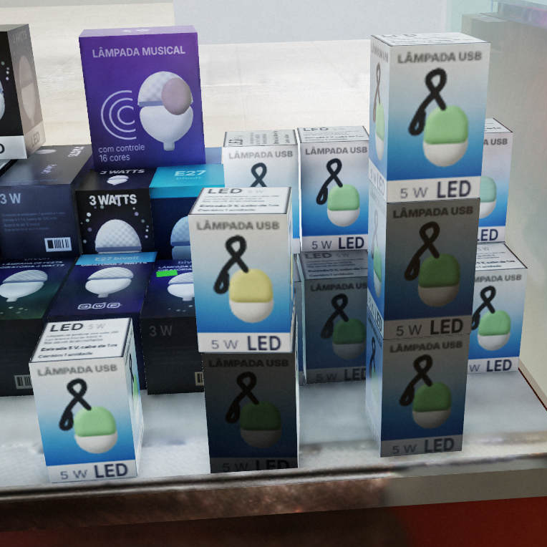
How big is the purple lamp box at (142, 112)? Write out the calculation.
Real size ≈ 13.6 cm
Edge pixels: (137, 27), (146, 168)
Size in pixels = √((146 - 137)² + (168 - 27)²) = 141 px
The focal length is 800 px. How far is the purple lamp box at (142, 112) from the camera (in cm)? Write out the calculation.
Depth = focal length · real size / size in pixels = 800 · 13.6 / 141 = 77.2 cm
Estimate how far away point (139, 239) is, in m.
0.752
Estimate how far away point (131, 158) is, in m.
0.793
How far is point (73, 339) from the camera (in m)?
0.540
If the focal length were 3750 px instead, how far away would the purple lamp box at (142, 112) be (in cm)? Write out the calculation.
Depth = focal length · real size / size in pixels = 3750 · 13.6 / 141 = 361.7 cm
